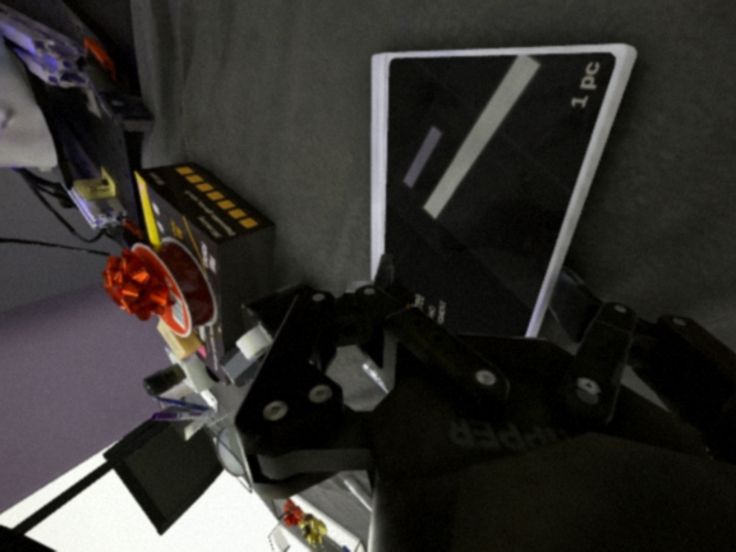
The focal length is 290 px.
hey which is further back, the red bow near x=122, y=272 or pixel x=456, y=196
the red bow near x=122, y=272
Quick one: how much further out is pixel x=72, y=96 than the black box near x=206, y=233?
roughly 19.6 centimetres
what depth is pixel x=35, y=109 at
roughly 41.6 centimetres
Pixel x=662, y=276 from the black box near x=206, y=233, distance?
roughly 31.6 centimetres
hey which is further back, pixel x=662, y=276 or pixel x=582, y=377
pixel x=662, y=276
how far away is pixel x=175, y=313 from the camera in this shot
roughly 32.2 centimetres
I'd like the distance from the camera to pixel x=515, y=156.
roughly 12.3 centimetres
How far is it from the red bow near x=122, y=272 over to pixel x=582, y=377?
roughly 34.7 centimetres
